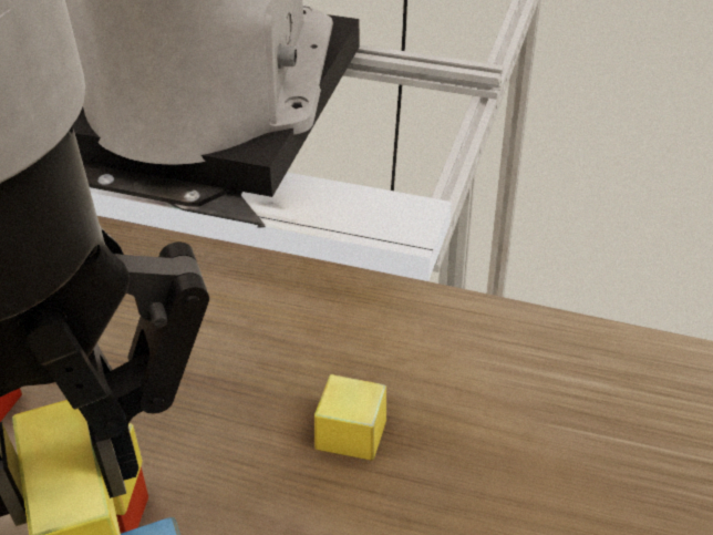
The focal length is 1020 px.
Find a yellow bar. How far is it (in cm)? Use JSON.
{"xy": [62, 523], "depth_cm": 36.5}
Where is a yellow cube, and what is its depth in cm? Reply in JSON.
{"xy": [360, 420], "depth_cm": 50.0}
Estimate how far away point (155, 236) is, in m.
0.646
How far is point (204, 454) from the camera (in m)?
0.521
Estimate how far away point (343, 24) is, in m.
0.795
